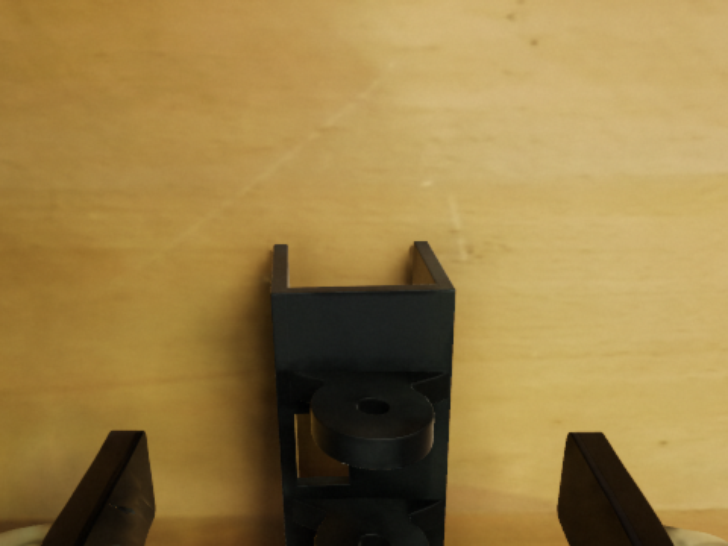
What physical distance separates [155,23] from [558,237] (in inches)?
4.14

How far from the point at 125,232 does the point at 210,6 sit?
2.24 inches

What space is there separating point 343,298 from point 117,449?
0.05 metres

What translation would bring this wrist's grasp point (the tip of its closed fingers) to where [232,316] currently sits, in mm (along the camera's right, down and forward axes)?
(-32, -24, 20)

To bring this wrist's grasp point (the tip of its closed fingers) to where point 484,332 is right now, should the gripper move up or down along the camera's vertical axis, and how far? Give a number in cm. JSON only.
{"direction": "up", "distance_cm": 2.0}

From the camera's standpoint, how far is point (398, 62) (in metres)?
0.15

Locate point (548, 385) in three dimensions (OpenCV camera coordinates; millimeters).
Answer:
(48, 30, 181)

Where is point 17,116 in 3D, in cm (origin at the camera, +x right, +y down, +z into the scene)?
(-8.0, -3.6, 15.6)

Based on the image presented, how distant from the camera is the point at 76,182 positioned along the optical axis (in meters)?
0.16

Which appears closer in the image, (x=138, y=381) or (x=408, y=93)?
(x=408, y=93)

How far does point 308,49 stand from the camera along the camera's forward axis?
151 millimetres

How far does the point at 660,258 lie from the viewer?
0.17m

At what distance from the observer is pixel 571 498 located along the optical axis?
0.447 feet

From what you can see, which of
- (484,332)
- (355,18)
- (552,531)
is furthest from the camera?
(552,531)

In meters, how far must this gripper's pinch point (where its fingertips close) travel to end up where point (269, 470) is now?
0.05

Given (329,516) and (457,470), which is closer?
(329,516)

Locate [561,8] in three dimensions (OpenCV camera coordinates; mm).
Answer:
(43, -57, 149)

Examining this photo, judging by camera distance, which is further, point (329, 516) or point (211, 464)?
point (211, 464)

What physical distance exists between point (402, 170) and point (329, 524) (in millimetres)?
81

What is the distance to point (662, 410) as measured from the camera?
18.4cm

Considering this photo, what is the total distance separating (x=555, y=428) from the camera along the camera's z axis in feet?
0.61

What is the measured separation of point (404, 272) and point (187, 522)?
0.321 ft

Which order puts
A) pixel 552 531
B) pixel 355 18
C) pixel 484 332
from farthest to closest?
pixel 552 531, pixel 484 332, pixel 355 18

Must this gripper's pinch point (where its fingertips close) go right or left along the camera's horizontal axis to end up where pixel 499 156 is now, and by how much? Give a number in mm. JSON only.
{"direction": "right", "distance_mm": 33}

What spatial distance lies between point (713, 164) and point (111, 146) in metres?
0.14

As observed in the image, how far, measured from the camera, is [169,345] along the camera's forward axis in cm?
17.6

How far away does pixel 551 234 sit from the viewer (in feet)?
0.55
